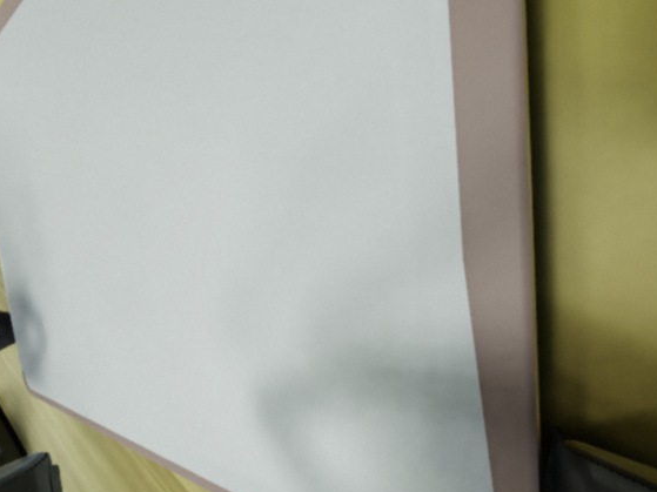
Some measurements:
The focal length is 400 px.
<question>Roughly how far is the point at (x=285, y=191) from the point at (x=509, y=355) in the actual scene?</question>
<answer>~6cm</answer>
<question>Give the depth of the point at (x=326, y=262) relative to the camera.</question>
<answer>~9cm</answer>
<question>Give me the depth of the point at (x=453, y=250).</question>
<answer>~8cm</answer>
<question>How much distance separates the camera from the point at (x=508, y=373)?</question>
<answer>~7cm</answer>
